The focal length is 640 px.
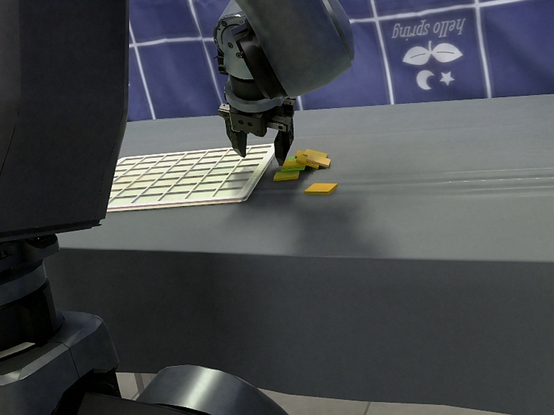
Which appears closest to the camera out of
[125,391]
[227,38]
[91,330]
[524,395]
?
[91,330]

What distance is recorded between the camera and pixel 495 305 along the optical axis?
46.0cm

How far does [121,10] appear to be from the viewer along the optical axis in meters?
0.381

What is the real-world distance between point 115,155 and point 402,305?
239 millimetres

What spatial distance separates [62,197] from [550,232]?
0.347 meters

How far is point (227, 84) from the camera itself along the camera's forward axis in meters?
0.661

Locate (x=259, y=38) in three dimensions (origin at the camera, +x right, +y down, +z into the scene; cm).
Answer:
(-1.1, -10.9, 41.4)

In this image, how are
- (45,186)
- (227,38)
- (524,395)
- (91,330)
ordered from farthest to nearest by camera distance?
(227,38)
(524,395)
(91,330)
(45,186)

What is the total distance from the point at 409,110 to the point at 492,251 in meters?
0.549

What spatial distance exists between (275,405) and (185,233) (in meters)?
0.198

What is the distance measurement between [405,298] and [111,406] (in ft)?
0.735

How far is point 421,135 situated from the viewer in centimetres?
81.8

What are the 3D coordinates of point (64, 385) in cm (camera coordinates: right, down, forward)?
(-12.6, 10.6, 38.1)

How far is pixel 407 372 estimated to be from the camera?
50.5 centimetres

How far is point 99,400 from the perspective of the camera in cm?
39.0

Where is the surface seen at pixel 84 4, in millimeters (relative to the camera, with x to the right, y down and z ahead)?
(-106, -111, 350)

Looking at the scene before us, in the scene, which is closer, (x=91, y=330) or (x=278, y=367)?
(x=91, y=330)

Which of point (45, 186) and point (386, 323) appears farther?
point (386, 323)

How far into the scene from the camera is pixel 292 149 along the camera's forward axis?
2.742ft

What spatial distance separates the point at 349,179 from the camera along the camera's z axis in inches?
26.50

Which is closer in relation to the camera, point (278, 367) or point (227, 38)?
point (278, 367)

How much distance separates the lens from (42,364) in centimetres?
37.0

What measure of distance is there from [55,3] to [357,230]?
0.980 ft
